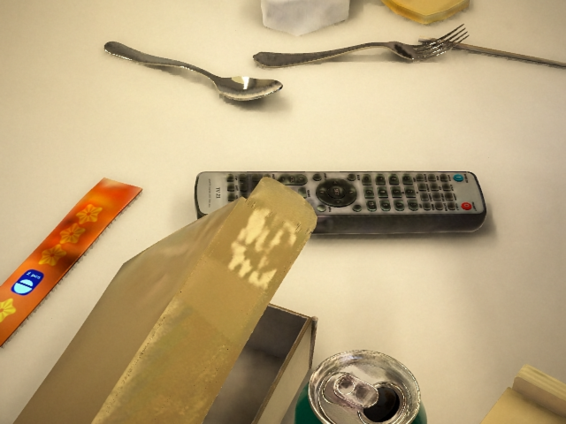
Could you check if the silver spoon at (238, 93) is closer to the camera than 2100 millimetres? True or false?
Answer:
True
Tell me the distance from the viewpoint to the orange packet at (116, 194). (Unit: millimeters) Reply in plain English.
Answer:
The camera is separated from the orange packet at (116, 194) by 829 millimetres.
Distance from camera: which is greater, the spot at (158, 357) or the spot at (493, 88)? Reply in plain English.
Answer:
Comparing the spot at (158, 357) with the spot at (493, 88), the object at greater depth is the spot at (493, 88).
